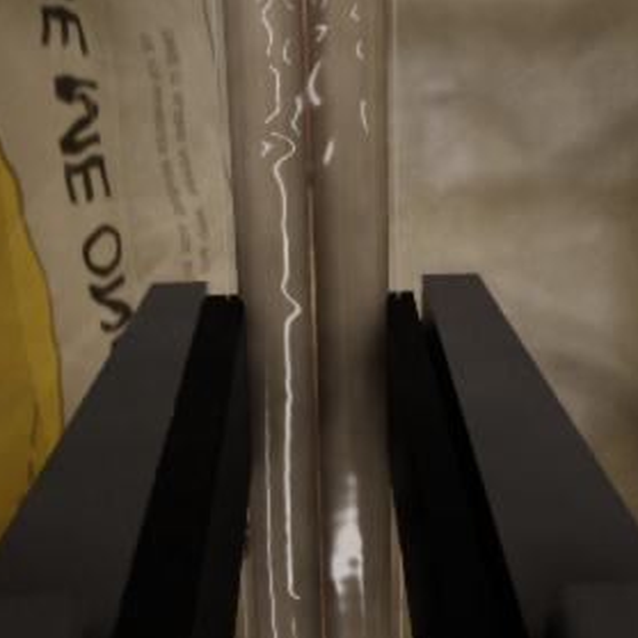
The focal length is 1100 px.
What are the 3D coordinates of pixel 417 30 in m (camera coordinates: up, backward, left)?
(0.059, -0.232, -0.020)

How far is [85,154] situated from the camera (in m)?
0.22

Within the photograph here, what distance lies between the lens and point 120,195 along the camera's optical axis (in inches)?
8.97

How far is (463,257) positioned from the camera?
243mm

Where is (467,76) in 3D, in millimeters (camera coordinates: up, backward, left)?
(50, -233, -31)

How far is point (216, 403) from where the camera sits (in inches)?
2.44

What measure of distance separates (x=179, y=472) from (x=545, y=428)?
0.062 ft

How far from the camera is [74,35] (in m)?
0.21

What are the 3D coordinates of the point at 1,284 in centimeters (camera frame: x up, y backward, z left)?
(0.6, -19.3, 5.6)

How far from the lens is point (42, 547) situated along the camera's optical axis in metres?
0.05

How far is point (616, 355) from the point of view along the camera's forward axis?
0.24 metres

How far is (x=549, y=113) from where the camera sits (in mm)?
230

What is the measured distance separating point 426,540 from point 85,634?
0.063ft

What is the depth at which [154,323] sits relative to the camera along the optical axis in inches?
2.89
